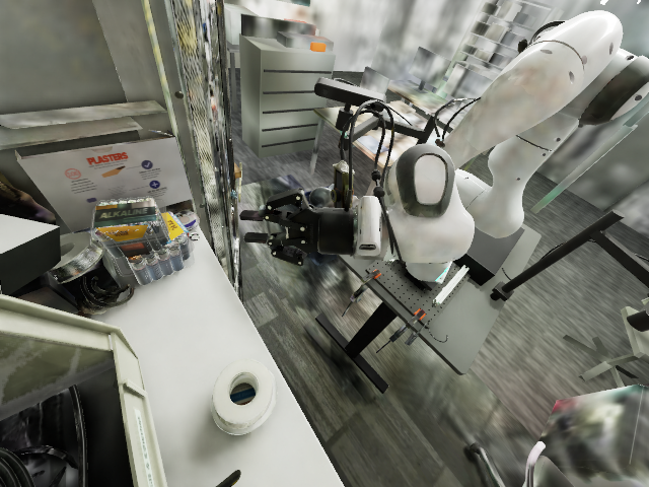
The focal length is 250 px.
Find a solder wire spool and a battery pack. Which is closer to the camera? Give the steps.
Solder wire spool: at (223, 405), depth ≈ 22.2 cm
Battery pack: at (139, 235), depth ≈ 28.9 cm
Compare the depths: 22.2 < 28.9
Answer: solder wire spool
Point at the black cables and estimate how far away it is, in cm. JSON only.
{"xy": [83, 475], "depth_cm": 17.0}
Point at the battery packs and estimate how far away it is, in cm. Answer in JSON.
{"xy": [139, 267], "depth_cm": 31.2}
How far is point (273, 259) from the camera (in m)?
2.085
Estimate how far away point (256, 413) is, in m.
0.224
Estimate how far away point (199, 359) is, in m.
0.299
